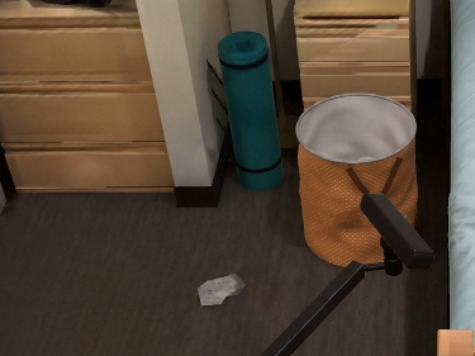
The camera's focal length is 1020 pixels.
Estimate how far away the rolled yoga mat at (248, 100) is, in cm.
379.1
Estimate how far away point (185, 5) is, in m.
3.264
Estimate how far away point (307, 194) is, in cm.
333.3
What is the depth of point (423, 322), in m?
3.193
